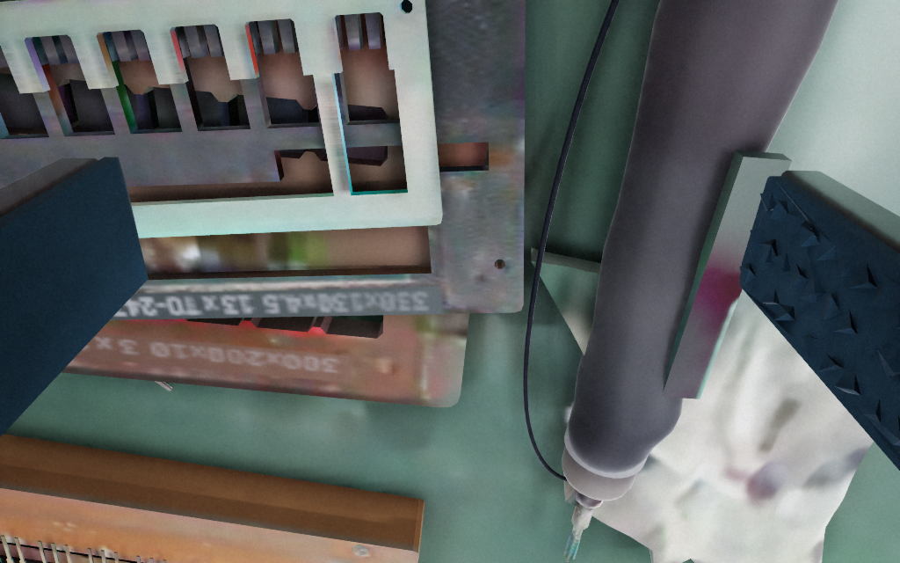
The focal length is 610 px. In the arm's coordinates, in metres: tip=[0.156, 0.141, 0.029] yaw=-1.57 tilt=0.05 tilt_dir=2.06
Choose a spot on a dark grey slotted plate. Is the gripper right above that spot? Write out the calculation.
Dark grey slotted plate: pixel (479, 90)
Going straight down, the gripper lands at: (460, 97)
Offset right in the picture ≈ 0.005 m
Offset up in the picture ≈ 0.002 m
Picture right, in the arm's axes = (cos(yaw), sin(yaw)) = (cos(-1.57), sin(-1.57)) = (0.001, -1.000)
Picture up, in the arm's axes = (-sin(yaw), cos(yaw)) = (1.000, 0.001)
Move = offset right × picture right + offset up × picture up = 0.005 × (0.001, -1.000) + 0.002 × (1.000, 0.001) = (0.002, -0.005) m
New position = tip + move = (0.156, 0.141) + (0.002, -0.005) = (0.158, 0.136) m
Distance to move = √(0.002² + (-0.005)²) = 0.005 m
Lined up (within 0.02 m)? 0.005 < 0.02, so yes
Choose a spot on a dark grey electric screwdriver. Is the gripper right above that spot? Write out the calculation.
Dark grey electric screwdriver: pixel (720, 160)
Going straight down, the gripper lands at: (460, 97)
Offset right in the picture ≈ 0.066 m
Offset up in the picture ≈ -0.009 m
Picture right, in the arm's axes = (cos(yaw), sin(yaw)) = (cos(-1.57), sin(-1.57)) = (0.001, -1.000)
Picture up, in the arm's axes = (-sin(yaw), cos(yaw)) = (1.000, 0.001)
Move = offset right × picture right + offset up × picture up = 0.066 × (0.001, -1.000) + (-0.009) × (1.000, 0.001) = (-0.009, -0.066) m
New position = tip + move = (0.156, 0.141) + (-0.009, -0.066) = (0.147, 0.075) m
Distance to move = √((-0.009)² + (-0.066)²) = 0.067 m
Lined up (within 0.02 m)? 0.067 ≥ 0.02, so no
